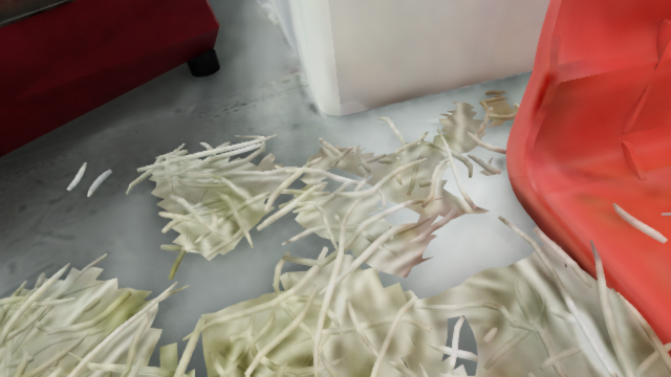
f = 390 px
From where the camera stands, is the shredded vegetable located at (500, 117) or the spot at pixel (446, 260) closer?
the spot at pixel (446, 260)
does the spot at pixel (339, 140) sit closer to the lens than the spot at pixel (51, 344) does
no
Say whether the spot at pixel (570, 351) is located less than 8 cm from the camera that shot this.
no
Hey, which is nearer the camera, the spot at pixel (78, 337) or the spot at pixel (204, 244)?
the spot at pixel (78, 337)
